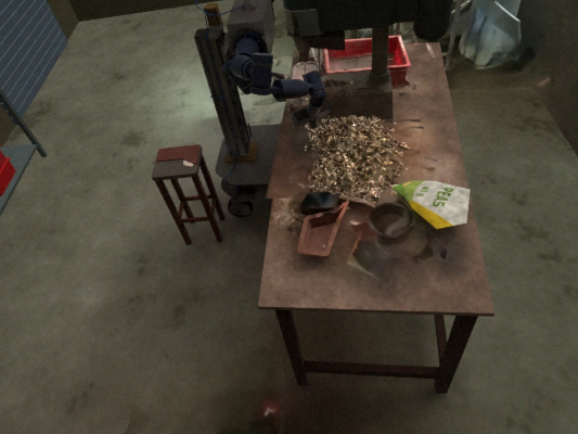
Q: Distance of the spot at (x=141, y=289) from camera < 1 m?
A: no
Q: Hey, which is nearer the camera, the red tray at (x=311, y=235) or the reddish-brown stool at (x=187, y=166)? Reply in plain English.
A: Looks like the red tray.
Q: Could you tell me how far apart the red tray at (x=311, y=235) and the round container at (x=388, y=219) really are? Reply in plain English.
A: They're about 0.30 m apart.
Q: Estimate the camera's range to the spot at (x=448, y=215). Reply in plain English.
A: Around 1.59 m.
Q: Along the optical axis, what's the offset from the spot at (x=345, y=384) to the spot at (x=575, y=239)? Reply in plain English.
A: Close to 0.37 m.
